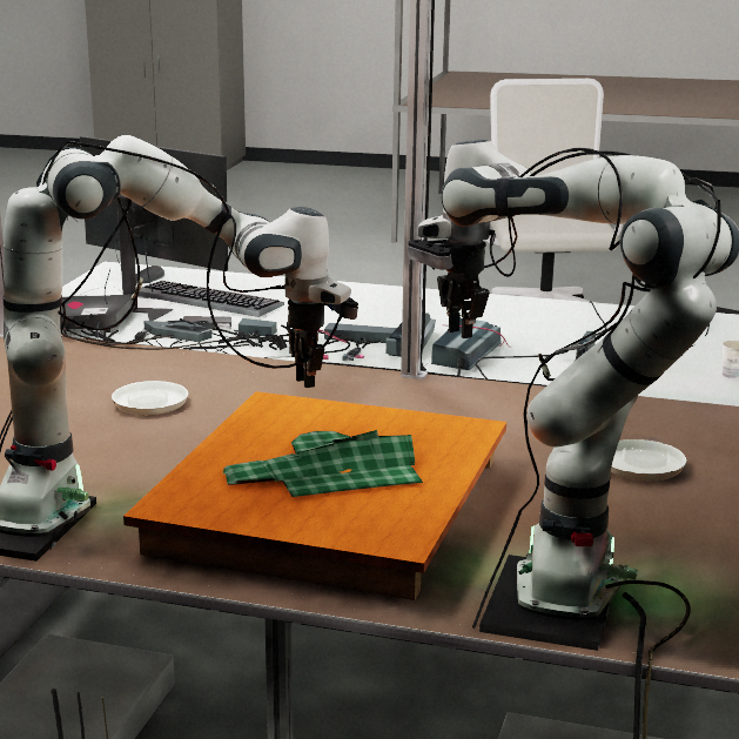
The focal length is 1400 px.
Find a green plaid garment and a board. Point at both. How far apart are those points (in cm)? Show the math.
Green plaid garment: pixel (358, 467), depth ≈ 277.9 cm
Board: pixel (380, 533), depth ≈ 254.3 cm
Offset in the image plane ≈ 12.5 cm
Depth offset = 277.9 − 254.3 = 23.6 cm
Straight-line distance = √(offset in the image plane² + depth offset²) = √(12.5² + 23.6²) = 26.7 cm
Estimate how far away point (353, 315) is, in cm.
280.8
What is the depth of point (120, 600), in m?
3.973
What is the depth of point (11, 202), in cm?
258.6
